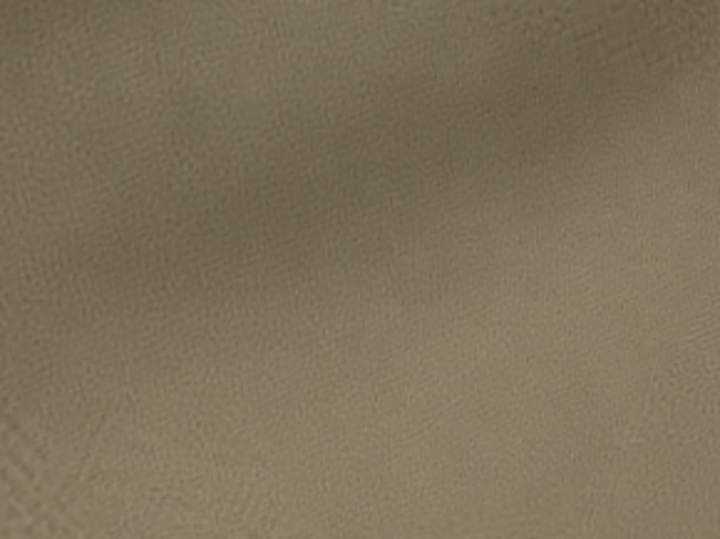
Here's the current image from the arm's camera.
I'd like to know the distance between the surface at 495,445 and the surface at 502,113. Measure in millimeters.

96 millimeters

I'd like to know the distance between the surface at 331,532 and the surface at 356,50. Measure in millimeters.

128 millimeters

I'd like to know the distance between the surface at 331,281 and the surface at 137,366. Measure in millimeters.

55 millimeters

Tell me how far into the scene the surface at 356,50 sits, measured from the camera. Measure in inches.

12.4 inches

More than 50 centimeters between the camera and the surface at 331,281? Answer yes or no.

no

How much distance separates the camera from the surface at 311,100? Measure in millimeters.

312 millimeters

